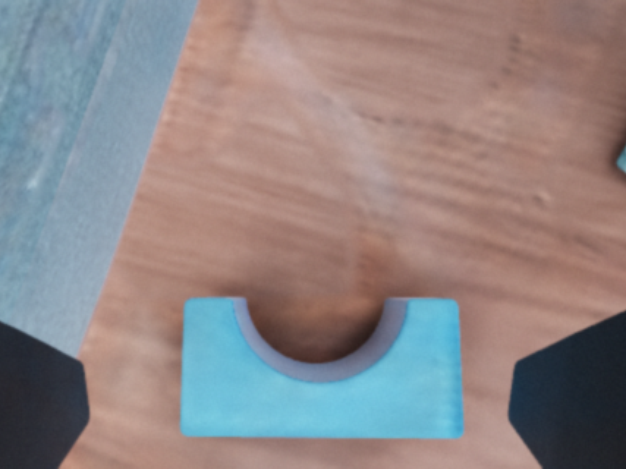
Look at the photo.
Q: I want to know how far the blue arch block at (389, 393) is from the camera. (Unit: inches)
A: 4.0in
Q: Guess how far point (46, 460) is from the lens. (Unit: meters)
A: 0.065m
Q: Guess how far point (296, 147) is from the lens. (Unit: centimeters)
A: 13.8cm
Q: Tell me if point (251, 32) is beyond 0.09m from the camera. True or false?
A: true
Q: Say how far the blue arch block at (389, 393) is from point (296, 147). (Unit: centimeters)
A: 7.5cm
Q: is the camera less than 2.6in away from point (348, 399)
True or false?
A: false
